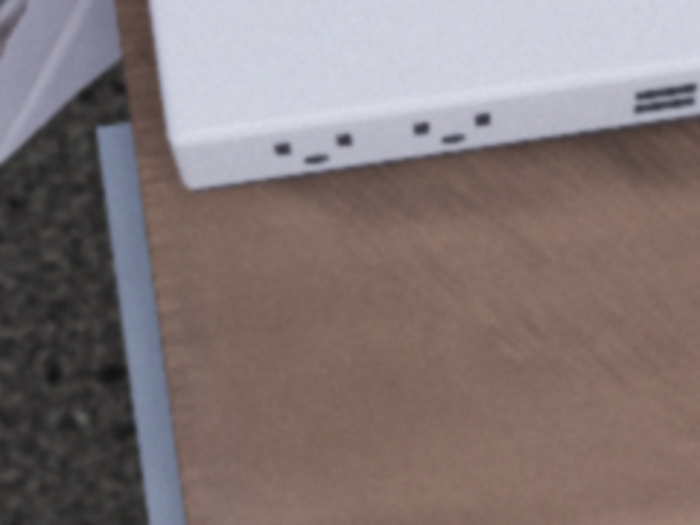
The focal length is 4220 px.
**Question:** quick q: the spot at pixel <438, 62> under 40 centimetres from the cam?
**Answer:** no

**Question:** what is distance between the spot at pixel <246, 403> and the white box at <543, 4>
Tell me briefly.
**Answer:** They're about 10.7 centimetres apart.

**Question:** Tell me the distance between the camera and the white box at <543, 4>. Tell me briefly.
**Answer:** Approximately 86.2 centimetres.

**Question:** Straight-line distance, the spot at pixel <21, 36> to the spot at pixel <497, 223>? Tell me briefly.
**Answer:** 12.2 centimetres or so.

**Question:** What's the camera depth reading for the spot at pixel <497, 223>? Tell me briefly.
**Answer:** Roughly 89.7 centimetres from the viewpoint.

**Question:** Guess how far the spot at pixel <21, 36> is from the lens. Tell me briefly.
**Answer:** 94.5 centimetres.

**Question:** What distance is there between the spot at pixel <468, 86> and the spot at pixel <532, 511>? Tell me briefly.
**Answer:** The distance is about 9.2 centimetres.

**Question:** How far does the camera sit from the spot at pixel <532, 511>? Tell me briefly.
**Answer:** The spot at pixel <532, 511> sits about 88.3 centimetres away.

